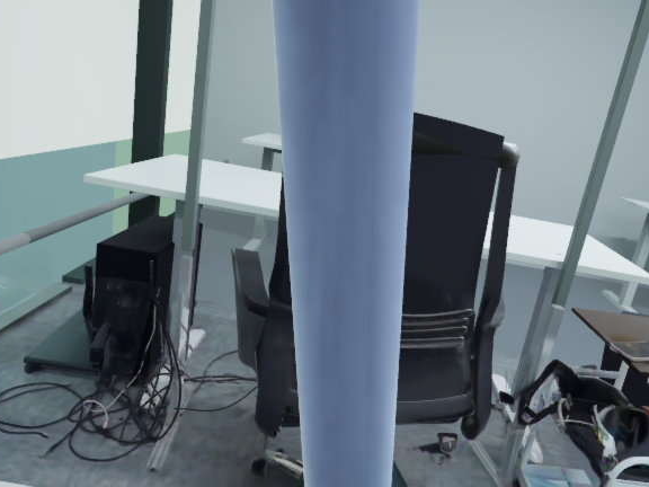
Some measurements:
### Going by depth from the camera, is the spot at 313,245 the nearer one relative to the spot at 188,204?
yes

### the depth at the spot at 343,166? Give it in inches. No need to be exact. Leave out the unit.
1

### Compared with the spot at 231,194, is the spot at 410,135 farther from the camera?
no

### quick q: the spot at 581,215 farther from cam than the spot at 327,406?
yes

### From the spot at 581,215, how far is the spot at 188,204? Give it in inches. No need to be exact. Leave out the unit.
43

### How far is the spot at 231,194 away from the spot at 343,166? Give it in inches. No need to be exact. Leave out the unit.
63

